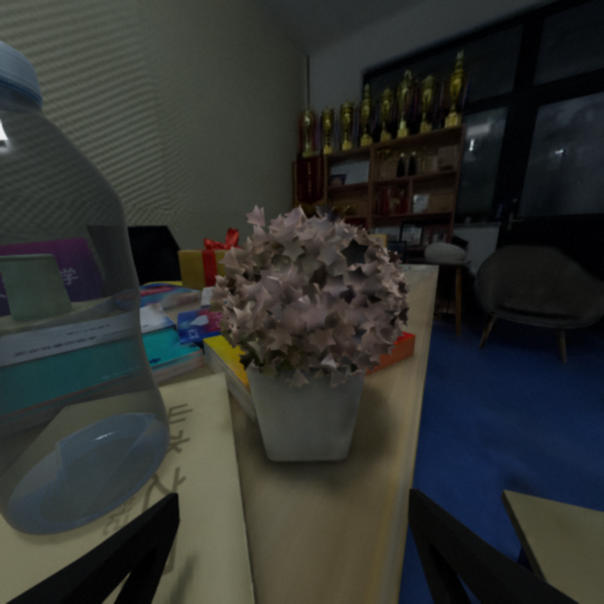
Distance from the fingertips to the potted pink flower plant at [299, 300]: 81 mm.
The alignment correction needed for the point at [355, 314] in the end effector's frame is 29 mm right and 70 mm up.
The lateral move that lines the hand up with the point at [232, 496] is 34 mm left.
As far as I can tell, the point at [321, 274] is 118 mm from the camera.
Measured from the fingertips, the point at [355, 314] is 81 mm away.
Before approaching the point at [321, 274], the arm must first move 13 mm right and 90 mm up.
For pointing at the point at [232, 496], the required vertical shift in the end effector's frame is down.
